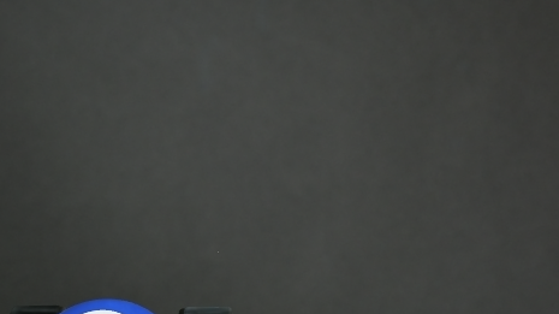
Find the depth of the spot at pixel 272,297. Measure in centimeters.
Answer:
34.7
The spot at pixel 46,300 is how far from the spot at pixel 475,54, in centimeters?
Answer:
15.9
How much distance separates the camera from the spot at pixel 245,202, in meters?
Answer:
0.354
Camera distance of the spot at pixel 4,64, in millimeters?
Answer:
364
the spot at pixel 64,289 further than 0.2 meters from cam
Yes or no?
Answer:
Yes.
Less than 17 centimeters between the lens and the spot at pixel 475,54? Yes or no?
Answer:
No.
